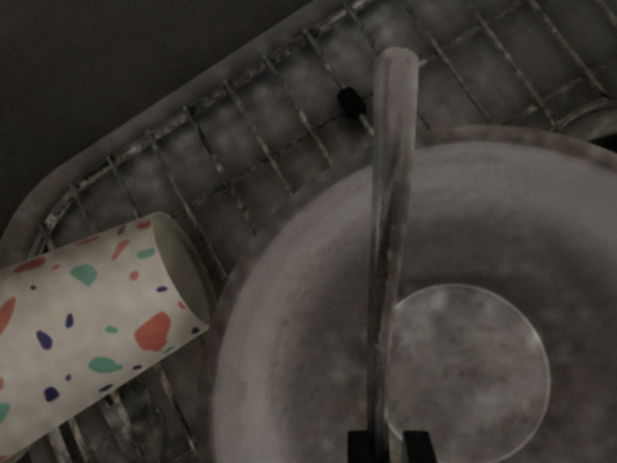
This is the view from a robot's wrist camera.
viewer distance to the utensil at pixel [387, 124]: 0.117 m.
the utensil at pixel [387, 124] to the spot at pixel [362, 340] dist: 0.145 m.
depth at the wire sink grid at pixel [347, 102]: 0.253 m.
the spot at pixel [296, 50] observed depth: 0.269 m.
deeper object, the spot at pixel [362, 340] vs the spot at pixel [541, 202]: The spot at pixel [362, 340].
